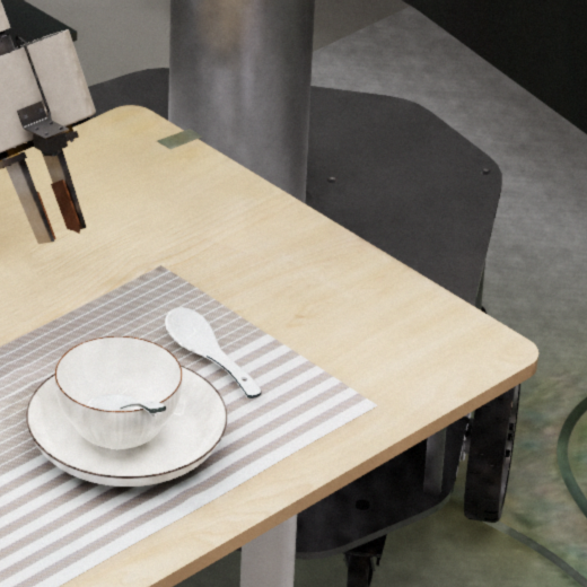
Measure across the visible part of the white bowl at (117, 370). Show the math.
Real size ≈ 11.1 cm
Edges: (56, 392), (180, 392)
Size in the image = 180 − 56 = 124 px
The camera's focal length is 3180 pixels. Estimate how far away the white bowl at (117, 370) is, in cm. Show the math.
Distance = focal length × real size ÷ size in the image = 3180 × 11.1 ÷ 124 = 284.7 cm
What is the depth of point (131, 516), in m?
2.818
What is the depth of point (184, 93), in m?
3.461
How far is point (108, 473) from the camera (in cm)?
285.5
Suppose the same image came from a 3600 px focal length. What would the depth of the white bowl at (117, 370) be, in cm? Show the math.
Distance = focal length × real size ÷ size in the image = 3600 × 11.1 ÷ 124 = 322.3 cm
